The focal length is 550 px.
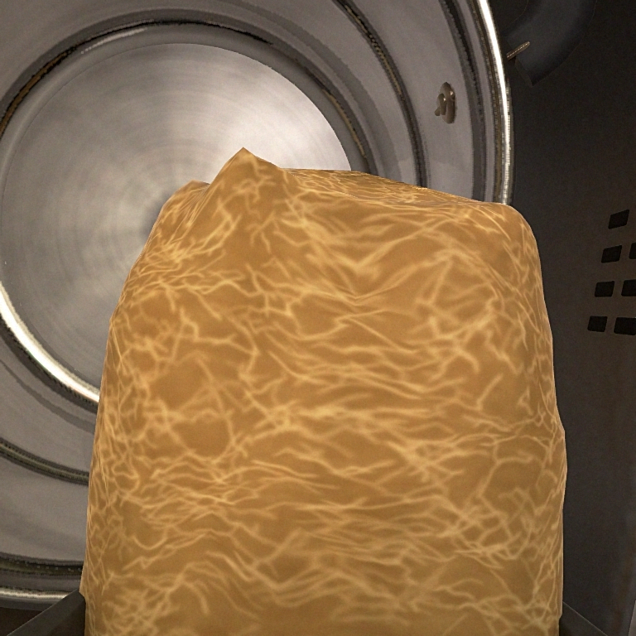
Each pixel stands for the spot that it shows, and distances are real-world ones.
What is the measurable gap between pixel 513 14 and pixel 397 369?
11.68 inches

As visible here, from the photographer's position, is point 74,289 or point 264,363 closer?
point 264,363

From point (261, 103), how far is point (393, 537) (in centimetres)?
29.9

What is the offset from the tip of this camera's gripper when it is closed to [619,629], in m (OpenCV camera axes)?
(0.076, 0.026, 0.038)

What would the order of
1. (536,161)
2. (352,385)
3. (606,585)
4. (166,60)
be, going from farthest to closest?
(166,60)
(536,161)
(606,585)
(352,385)

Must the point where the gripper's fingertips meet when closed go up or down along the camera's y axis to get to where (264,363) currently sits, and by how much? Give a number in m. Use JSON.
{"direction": "up", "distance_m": 0.047}

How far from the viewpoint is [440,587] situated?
7.5 cm

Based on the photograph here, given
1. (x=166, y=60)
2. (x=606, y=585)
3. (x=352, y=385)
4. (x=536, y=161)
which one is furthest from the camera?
(x=166, y=60)

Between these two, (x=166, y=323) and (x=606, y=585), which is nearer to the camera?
(x=166, y=323)

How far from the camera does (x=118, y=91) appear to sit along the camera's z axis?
12.82 inches

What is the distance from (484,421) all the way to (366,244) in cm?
2.9

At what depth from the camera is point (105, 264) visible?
0.329 meters

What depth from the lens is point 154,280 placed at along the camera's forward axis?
79 millimetres

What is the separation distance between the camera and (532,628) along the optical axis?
8.0cm

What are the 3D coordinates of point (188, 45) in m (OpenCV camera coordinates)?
(-0.077, -0.161, 0.324)

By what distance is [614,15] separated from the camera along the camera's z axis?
20.0 cm

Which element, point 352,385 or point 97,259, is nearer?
point 352,385

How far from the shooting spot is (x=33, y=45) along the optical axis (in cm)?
30.9

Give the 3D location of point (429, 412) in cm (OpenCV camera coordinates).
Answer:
(1.5, 1.3, 7.4)

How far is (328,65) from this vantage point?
310 mm

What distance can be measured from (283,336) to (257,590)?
35 millimetres

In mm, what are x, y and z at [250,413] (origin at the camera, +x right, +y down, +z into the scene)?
(-9, 13, 76)

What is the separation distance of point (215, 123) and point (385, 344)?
11.31 inches

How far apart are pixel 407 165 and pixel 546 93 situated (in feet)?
0.231

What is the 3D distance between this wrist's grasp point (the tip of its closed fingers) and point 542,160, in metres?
0.213

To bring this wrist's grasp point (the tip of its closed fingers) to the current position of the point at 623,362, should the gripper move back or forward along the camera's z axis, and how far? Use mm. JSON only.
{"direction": "forward", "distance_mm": 54}

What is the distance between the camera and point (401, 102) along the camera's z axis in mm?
251
